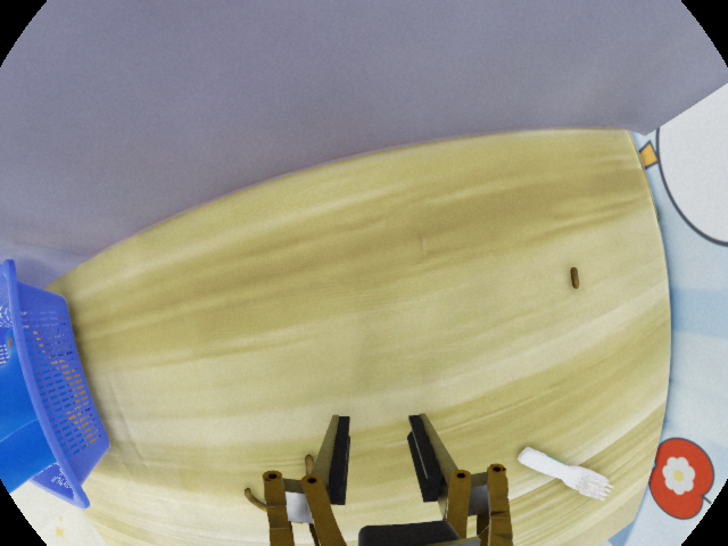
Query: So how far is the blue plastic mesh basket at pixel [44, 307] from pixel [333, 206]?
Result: 341 millimetres
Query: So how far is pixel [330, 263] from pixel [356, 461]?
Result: 171 millimetres
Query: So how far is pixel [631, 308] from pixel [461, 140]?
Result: 254 millimetres
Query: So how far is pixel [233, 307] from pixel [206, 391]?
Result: 85 millimetres
